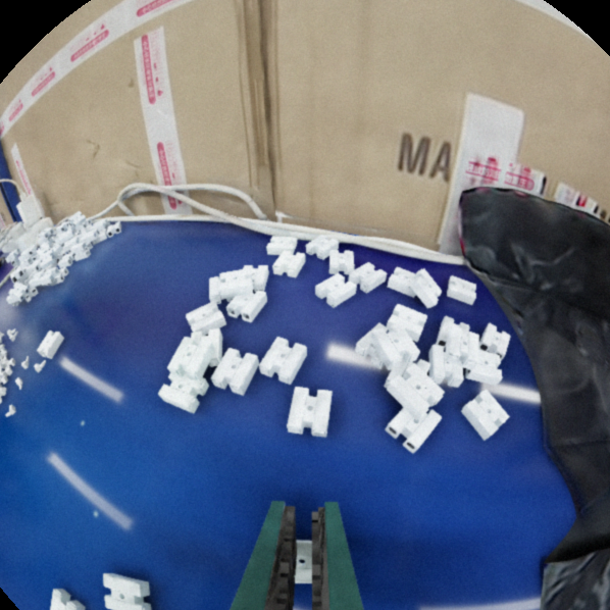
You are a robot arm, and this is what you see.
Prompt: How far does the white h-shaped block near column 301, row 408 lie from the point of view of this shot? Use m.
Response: 0.117 meters, roughly.

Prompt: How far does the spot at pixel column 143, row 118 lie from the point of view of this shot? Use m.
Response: 0.228 meters, roughly.

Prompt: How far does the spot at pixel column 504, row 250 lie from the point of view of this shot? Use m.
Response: 0.180 meters, roughly.

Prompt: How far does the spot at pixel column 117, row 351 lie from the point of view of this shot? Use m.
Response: 0.152 meters, roughly.

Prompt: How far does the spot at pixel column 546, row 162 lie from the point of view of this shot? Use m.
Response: 0.135 meters, roughly.

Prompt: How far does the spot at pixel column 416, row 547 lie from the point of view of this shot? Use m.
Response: 0.074 meters, roughly.

